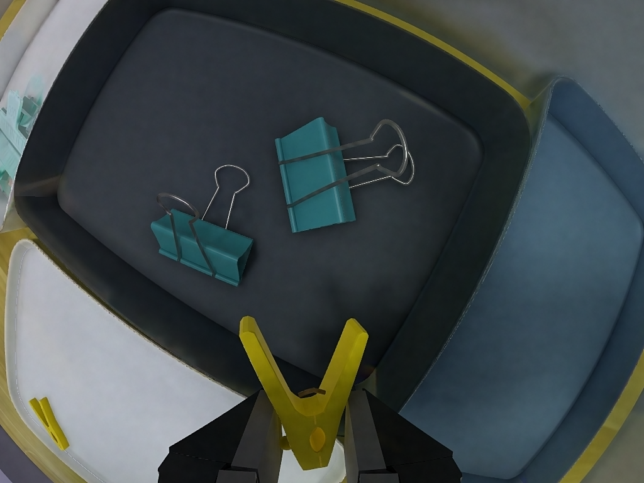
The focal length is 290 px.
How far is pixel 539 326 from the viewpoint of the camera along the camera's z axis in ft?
0.498

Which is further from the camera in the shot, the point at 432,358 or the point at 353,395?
the point at 432,358

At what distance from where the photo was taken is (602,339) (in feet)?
0.497

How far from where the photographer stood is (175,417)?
156 millimetres

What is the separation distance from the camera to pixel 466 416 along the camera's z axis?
0.506ft

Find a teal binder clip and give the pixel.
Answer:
(183, 241)

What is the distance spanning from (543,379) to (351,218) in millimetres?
183

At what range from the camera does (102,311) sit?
0.508ft

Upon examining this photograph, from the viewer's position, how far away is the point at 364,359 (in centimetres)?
15.4

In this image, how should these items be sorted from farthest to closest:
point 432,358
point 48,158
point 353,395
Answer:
point 48,158, point 432,358, point 353,395

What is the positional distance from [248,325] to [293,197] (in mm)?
87

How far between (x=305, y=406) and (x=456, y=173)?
0.138 meters

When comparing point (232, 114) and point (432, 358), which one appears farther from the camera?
point (232, 114)

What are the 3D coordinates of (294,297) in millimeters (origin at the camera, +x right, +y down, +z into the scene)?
(-15, 30, 153)

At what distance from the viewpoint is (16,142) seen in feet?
0.465

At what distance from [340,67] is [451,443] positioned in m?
0.253

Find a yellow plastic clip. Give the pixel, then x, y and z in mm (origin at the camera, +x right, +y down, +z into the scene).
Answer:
[299,422], at (-7, 53, 74)

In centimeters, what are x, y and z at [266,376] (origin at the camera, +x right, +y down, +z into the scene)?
(-1.4, 3.5, 7.0)

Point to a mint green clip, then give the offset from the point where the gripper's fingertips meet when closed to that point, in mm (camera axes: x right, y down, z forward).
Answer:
(16, 129), offset (-257, -156, 53)

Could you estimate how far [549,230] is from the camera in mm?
150
